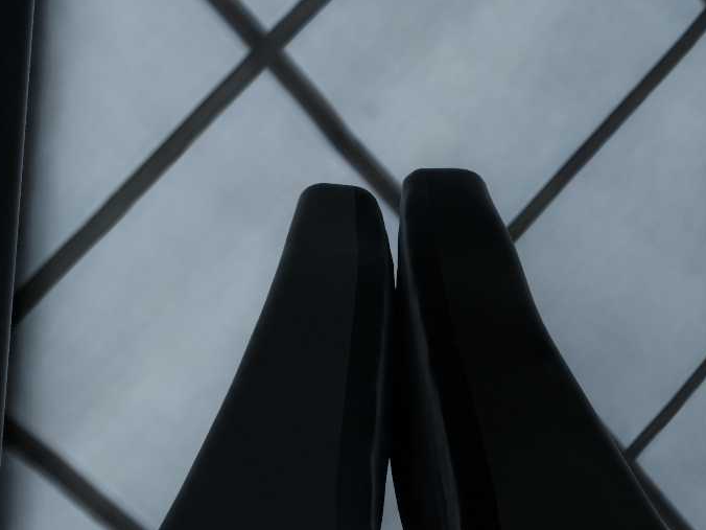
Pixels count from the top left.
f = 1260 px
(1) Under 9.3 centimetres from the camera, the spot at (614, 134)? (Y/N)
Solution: N.
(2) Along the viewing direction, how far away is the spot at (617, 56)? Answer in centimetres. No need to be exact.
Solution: Looks like 15 centimetres.
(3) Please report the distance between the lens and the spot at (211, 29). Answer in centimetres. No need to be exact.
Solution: I'd say 13 centimetres.
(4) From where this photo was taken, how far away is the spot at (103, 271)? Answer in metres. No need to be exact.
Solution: 0.13 metres, roughly.
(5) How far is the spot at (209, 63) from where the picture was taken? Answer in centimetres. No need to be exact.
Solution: The spot at (209, 63) sits about 13 centimetres away.
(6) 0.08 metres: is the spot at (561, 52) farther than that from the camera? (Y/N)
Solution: Y.
